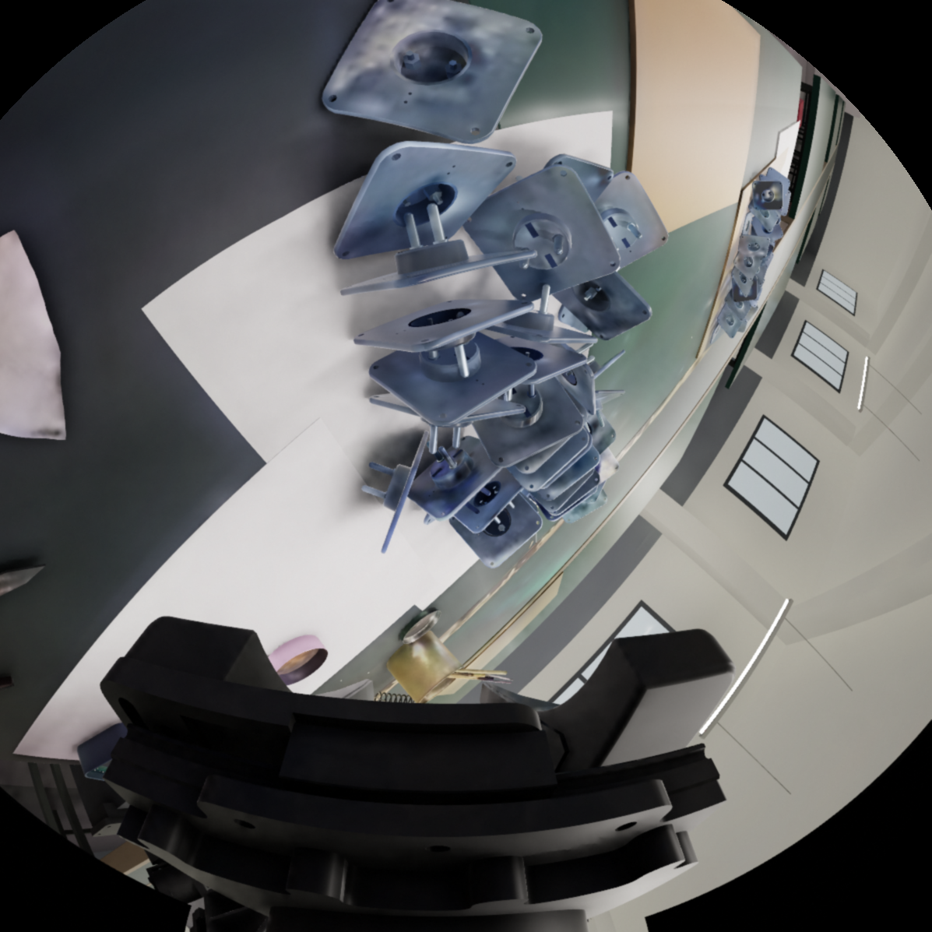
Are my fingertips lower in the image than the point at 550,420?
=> Yes
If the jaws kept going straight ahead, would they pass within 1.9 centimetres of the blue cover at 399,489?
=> No
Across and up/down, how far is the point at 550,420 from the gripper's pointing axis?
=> Right: 7.5 centimetres; up: 8.4 centimetres
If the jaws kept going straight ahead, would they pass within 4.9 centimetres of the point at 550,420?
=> No
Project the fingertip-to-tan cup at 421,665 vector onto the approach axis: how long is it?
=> 27.4 centimetres
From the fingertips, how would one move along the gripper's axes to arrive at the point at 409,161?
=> Left: 0.5 centimetres; up: 19.6 centimetres; forward: 2.3 centimetres
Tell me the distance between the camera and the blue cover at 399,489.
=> 23.7 centimetres
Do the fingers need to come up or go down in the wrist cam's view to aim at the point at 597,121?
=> Up
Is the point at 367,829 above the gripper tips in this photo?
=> No
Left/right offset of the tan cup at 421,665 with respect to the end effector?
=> Left: 1.4 centimetres
